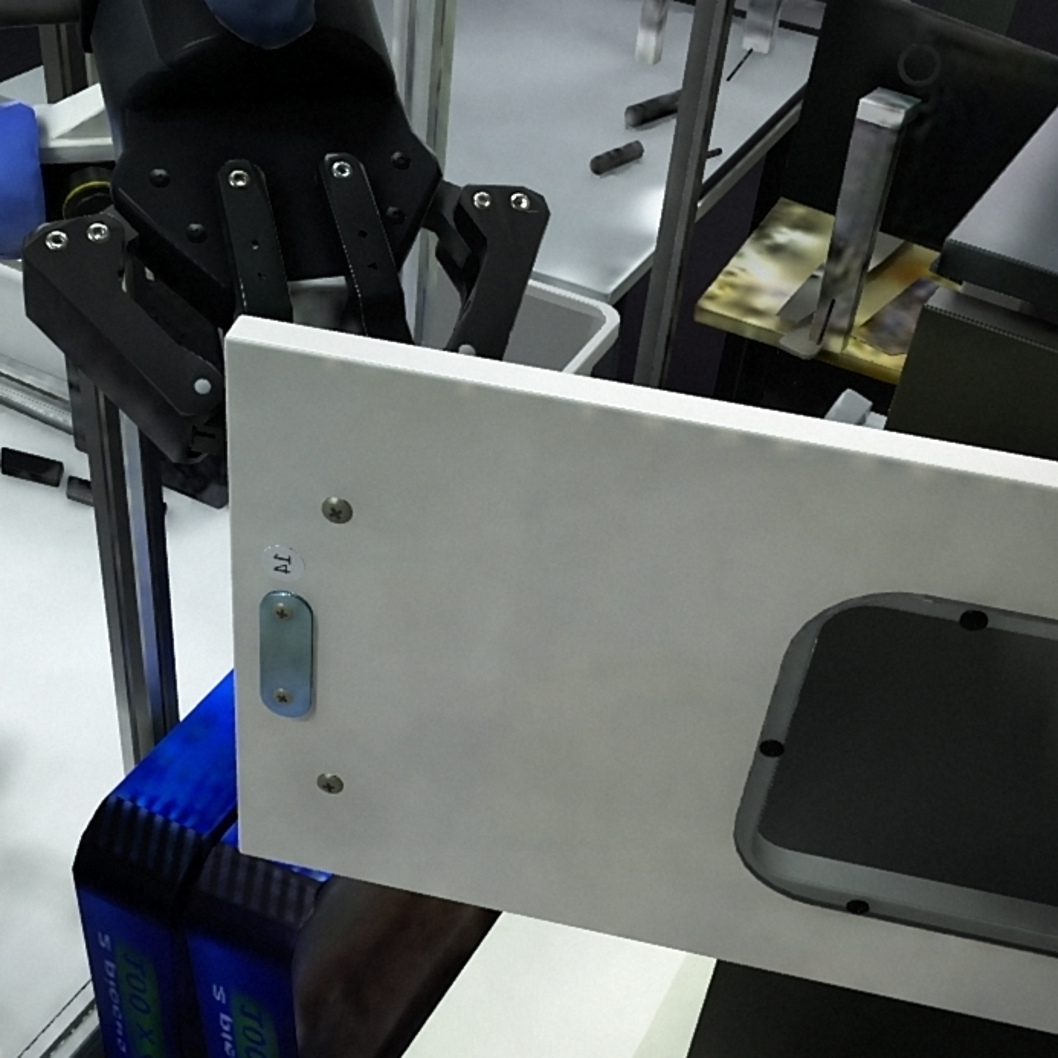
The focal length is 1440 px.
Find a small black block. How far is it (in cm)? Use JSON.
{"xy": [11, 466], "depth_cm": 186.6}
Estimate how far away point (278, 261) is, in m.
0.337
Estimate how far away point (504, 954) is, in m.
1.206
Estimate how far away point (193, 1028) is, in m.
1.190
